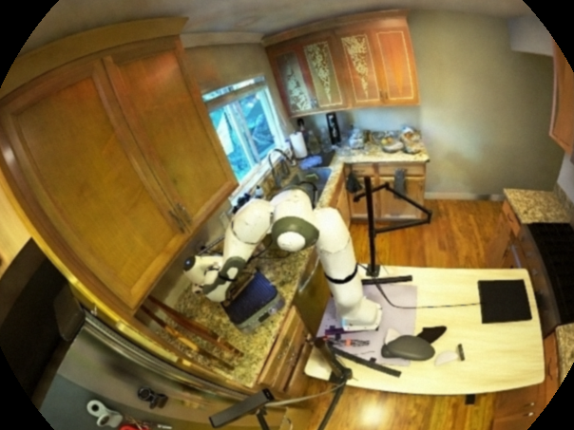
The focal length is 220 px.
From the cabinet at pixel <66, 175> to the spot at pixel <527, 240> it is 2270 mm.
From the viewpoint of this photo, the spot at pixel <170, 96> is 773 mm away.
Between the spot at pixel <345, 397> and the spot at pixel <211, 16>, the one closer to the camera is the spot at pixel <211, 16>.
